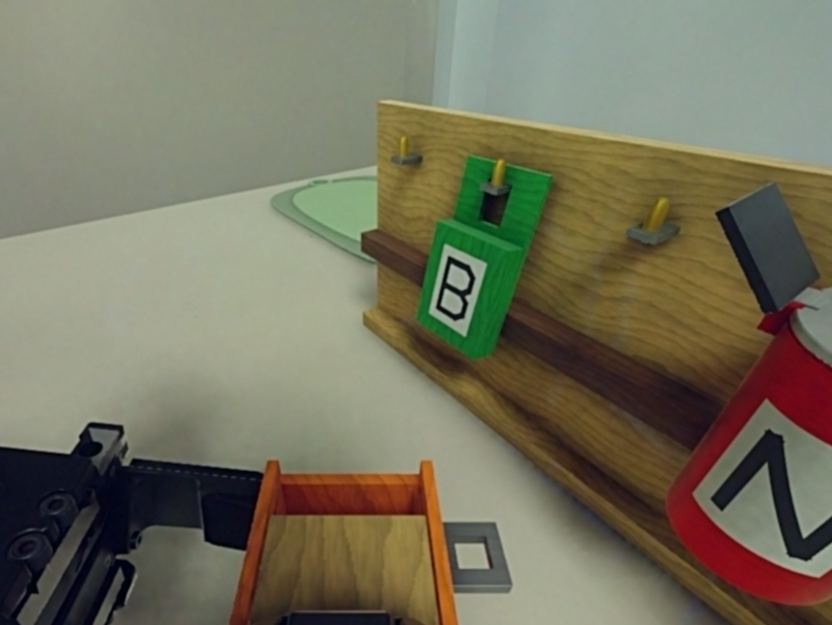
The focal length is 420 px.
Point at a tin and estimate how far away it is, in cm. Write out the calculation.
Position in the image: (735, 505)
Edge pixels: (773, 182), (773, 600)
Size in pixels = 600 − 182 = 418 px
Real size ≈ 10.4 cm
Distance from the camera = focal length × real size / size in pixels = 420 × 10.4 / 418 = 10.4 cm
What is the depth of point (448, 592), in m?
0.080
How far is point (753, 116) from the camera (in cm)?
96.8
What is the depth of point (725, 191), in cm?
12.8
